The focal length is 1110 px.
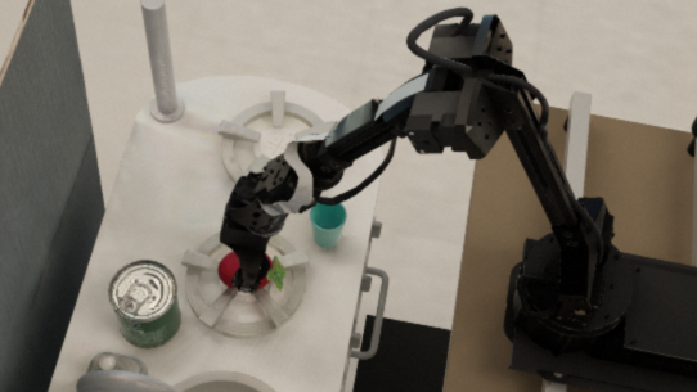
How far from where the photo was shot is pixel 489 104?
0.775 meters

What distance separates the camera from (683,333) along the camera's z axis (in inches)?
39.86

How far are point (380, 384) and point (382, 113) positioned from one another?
904mm

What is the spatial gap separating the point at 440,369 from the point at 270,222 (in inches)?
30.61

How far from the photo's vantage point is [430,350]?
1.722 metres

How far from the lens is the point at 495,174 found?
119.4 centimetres

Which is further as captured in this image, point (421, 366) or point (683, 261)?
point (421, 366)

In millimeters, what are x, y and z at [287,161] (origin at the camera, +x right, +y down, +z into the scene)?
(-50, -29, 916)

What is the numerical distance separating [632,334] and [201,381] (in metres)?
0.444

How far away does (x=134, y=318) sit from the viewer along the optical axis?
111.1cm

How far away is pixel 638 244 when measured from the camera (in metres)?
1.163

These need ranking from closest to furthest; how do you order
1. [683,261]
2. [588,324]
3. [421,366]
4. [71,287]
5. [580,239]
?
[580,239] → [588,324] → [683,261] → [71,287] → [421,366]

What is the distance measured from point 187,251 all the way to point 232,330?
101 millimetres

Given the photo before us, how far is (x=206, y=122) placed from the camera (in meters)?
1.313

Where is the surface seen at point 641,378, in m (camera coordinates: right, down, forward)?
(0.272, 0.170, 1.026)

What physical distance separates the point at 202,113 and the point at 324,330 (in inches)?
12.17

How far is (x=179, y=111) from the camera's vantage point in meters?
1.312

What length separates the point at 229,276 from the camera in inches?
45.88

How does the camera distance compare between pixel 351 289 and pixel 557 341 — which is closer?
pixel 557 341

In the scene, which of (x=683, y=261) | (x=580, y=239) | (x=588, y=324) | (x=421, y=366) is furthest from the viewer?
(x=421, y=366)

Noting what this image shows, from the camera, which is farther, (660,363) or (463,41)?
(660,363)

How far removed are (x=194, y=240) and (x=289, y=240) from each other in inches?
4.15

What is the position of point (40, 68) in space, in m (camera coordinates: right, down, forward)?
(-0.295, -0.122, 1.072)
